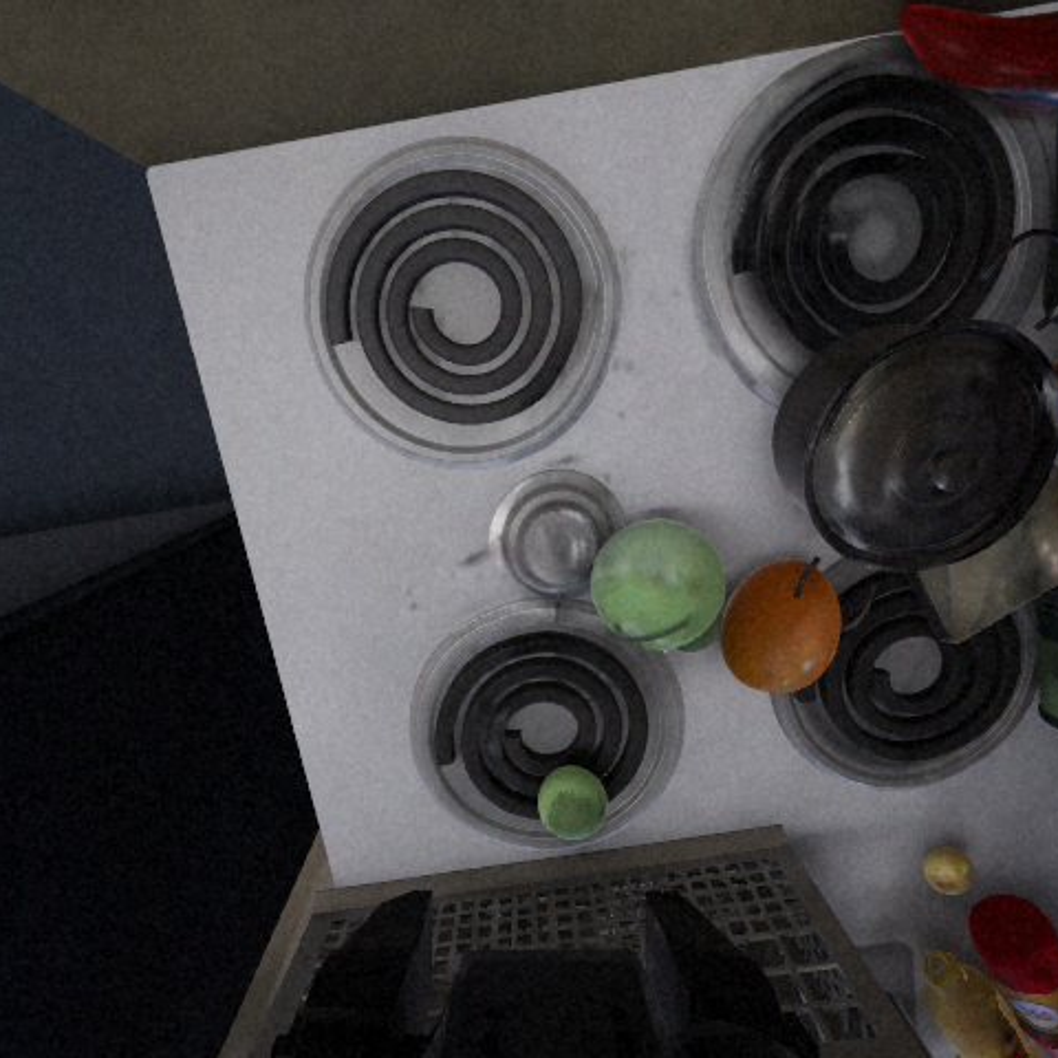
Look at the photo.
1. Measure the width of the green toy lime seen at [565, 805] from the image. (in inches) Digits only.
1.1
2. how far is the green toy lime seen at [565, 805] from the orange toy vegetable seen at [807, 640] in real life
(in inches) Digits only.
4.6
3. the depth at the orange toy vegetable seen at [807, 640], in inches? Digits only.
9.8
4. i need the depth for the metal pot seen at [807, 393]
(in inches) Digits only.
9.7
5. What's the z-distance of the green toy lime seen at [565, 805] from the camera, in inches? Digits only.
10.6
